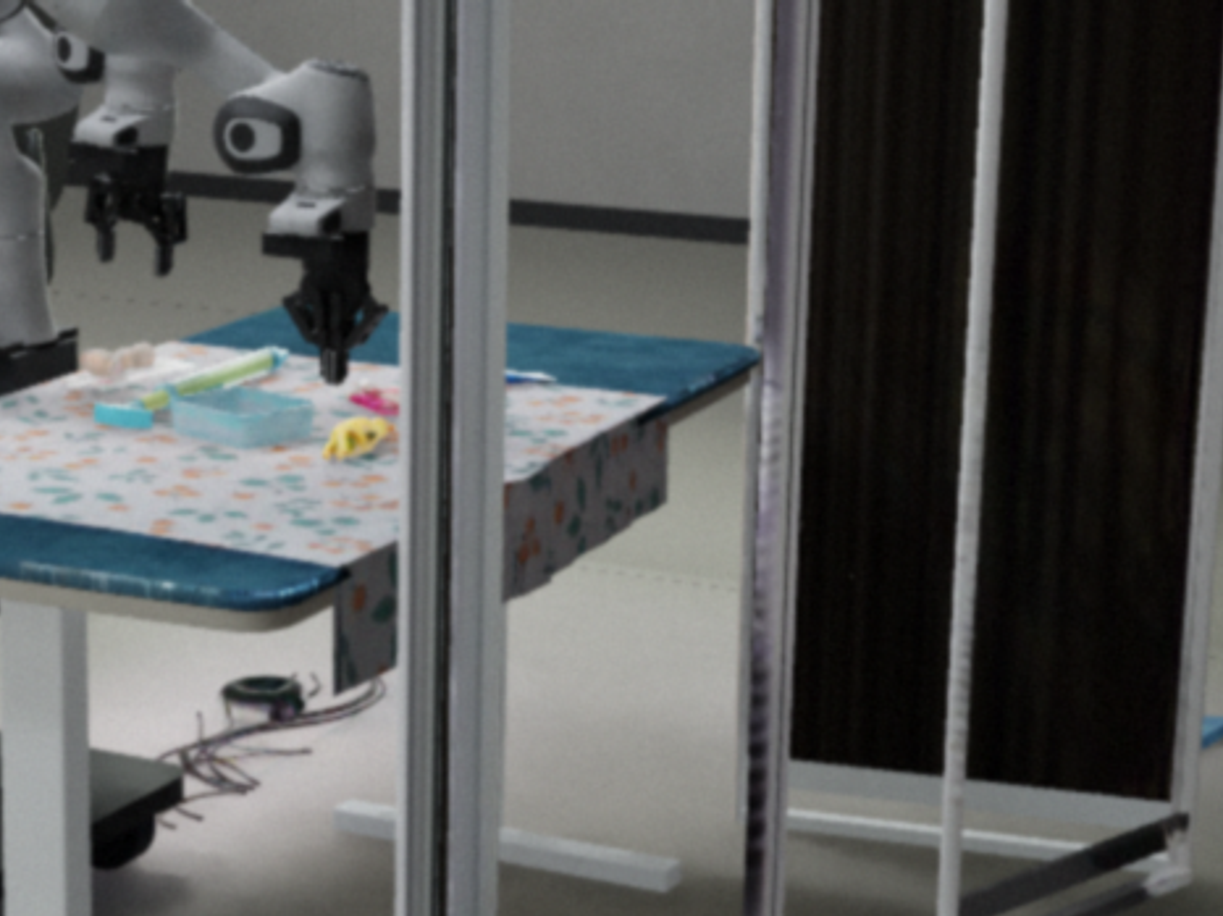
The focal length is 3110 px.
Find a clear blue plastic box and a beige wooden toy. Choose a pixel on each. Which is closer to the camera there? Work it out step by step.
Clear blue plastic box: at (234, 423), depth: about 344.5 cm
Beige wooden toy: at (116, 363), depth: about 379.3 cm
Comparison: 344.5 < 379.3
Closer: clear blue plastic box
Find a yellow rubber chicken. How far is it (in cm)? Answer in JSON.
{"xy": [352, 439], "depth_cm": 341.2}
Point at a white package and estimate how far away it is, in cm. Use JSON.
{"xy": [166, 368], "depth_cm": 386.6}
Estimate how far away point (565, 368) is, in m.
3.933
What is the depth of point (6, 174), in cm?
396.9
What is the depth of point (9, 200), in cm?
397.9
